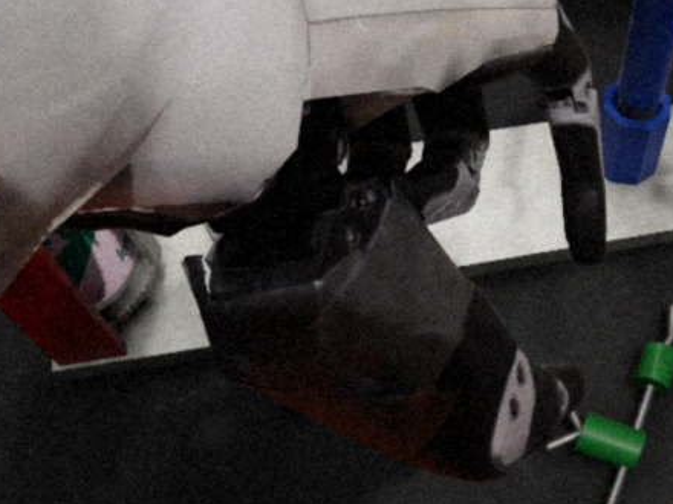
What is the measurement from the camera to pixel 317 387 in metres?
0.095

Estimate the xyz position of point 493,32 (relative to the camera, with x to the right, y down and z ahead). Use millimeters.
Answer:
(23, -33, 113)

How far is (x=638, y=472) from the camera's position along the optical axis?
0.889 feet

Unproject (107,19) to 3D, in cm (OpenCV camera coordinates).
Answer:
(-2.2, -2.2, 7.1)

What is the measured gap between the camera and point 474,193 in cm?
16.6

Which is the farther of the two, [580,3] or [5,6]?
[580,3]

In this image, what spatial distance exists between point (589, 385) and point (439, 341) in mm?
206

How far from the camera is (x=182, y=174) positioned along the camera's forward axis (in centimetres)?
8.5

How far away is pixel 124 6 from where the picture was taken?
7.2 cm

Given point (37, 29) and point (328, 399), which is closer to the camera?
point (37, 29)

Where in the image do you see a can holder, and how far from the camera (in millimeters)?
(153, 248), 322 millimeters

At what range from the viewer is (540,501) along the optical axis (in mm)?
272

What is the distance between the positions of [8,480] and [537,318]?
233 millimetres

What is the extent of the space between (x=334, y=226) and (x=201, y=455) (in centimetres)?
23.3

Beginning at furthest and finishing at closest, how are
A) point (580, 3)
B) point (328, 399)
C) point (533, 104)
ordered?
point (580, 3)
point (533, 104)
point (328, 399)

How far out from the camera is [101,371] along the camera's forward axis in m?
0.324

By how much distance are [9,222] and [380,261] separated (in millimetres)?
48

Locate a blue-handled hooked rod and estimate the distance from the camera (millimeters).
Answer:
(664,0), 240 millimeters

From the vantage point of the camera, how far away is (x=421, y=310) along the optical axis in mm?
105
